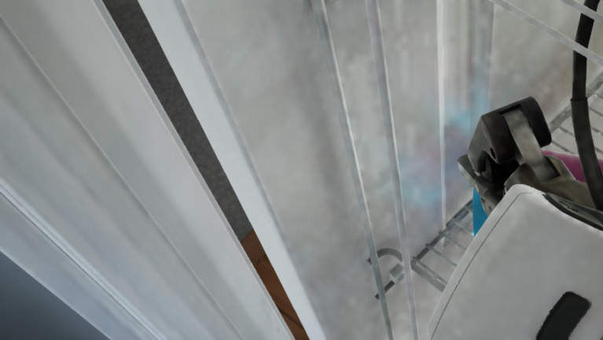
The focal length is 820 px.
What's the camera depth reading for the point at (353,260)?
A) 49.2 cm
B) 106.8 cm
A) 49.2 cm
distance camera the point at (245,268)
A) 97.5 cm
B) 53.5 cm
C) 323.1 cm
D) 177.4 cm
B) 53.5 cm
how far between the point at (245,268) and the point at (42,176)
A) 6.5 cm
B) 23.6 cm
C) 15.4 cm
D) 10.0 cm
B) 23.6 cm
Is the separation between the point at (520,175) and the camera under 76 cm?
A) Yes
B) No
A) Yes
